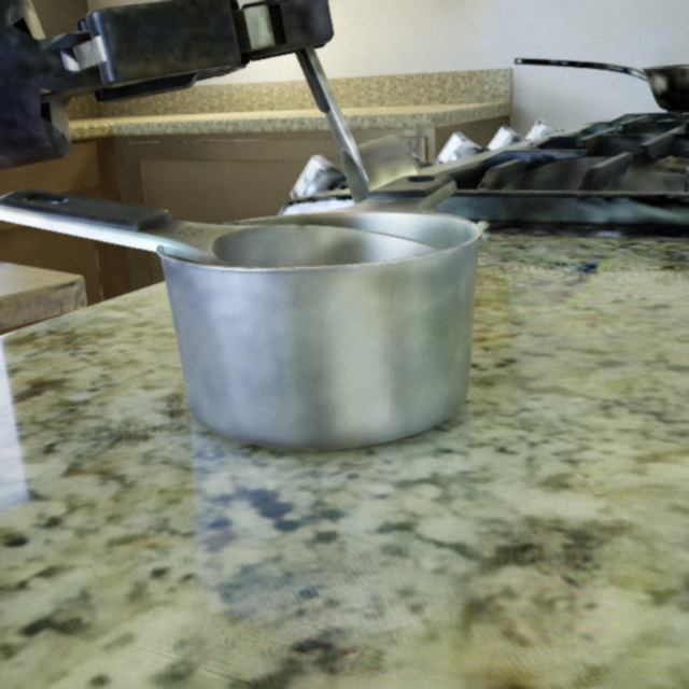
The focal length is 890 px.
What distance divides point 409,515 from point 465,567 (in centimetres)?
2.3

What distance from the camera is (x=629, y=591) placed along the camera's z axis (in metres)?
0.15

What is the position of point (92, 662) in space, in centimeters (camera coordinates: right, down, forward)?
(-4.0, 5.1, 14.1)

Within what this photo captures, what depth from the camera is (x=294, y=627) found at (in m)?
0.15

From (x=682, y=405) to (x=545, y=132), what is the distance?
94.4 centimetres

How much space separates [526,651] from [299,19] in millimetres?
316

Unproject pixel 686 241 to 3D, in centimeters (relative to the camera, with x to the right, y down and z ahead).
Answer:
(17.3, -5.2, 44.8)

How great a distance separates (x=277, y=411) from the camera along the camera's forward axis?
212 mm

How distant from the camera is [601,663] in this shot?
0.440 feet

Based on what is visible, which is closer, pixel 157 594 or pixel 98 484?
pixel 157 594

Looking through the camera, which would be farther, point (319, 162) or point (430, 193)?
point (319, 162)

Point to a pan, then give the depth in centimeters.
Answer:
[675, 94], 91.7 centimeters

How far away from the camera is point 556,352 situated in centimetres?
28.3

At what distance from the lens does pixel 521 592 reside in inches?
6.04

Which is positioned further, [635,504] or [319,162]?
[319,162]

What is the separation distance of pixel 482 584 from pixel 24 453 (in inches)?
4.99

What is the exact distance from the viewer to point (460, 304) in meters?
0.22

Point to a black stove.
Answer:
(546, 206)

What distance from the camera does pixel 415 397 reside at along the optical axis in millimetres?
216

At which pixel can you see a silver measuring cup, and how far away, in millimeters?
(298, 393), 209 millimeters
